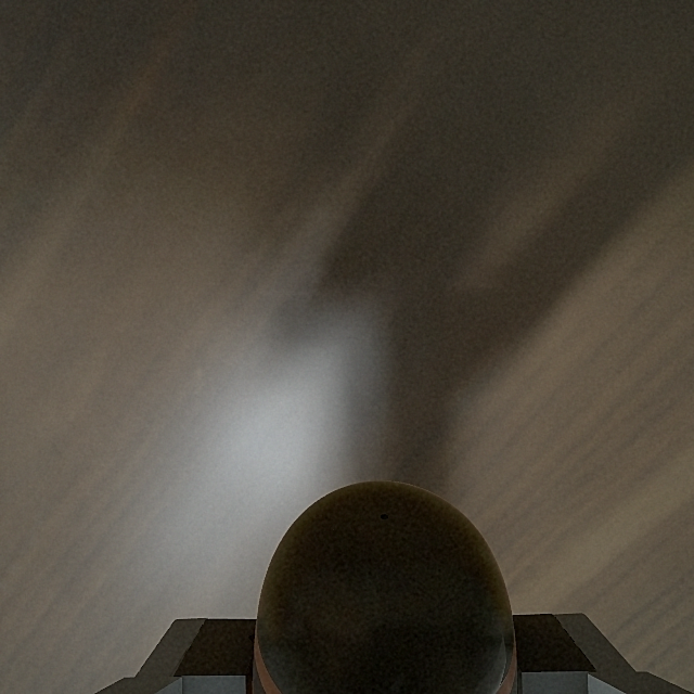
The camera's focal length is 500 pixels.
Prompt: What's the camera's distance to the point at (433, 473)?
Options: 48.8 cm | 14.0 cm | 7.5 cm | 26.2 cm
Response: 14.0 cm

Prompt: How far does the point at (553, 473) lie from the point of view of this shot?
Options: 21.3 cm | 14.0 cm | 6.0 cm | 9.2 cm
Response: 14.0 cm

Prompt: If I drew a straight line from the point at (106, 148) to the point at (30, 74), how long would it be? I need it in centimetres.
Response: 2.0 cm.

